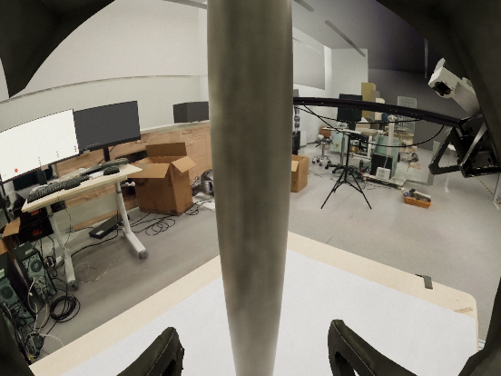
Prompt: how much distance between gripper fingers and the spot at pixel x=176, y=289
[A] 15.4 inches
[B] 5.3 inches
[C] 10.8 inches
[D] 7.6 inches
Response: [A] 15.4 inches

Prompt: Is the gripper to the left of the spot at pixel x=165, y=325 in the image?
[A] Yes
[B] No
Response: [B] No

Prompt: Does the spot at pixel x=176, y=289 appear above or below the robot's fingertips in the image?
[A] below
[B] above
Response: [B] above

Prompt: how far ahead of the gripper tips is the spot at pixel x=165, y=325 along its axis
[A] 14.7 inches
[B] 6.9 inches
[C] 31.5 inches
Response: [B] 6.9 inches

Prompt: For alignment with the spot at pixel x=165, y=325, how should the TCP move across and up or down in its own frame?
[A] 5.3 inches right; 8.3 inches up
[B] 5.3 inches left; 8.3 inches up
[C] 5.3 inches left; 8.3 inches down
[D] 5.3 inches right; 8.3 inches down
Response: [C] 5.3 inches left; 8.3 inches down

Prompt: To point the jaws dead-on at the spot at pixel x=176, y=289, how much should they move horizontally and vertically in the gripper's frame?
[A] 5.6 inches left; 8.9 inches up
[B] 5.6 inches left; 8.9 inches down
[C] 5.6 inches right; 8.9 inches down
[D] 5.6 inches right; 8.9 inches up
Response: [B] 5.6 inches left; 8.9 inches down

